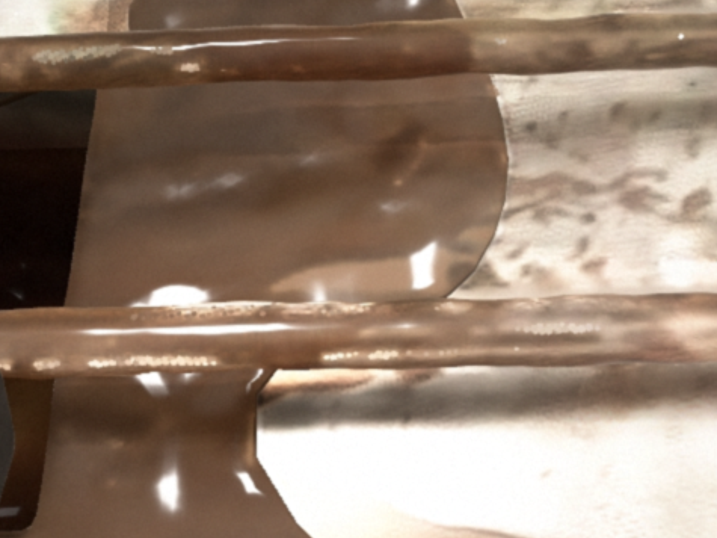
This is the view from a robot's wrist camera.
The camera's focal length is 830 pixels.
the spot at <535, 123> camera range: 25.2 cm
measured depth of the spot at <607, 497>: 20.4 cm
camera-to-spot at <261, 251> distance: 23.7 cm
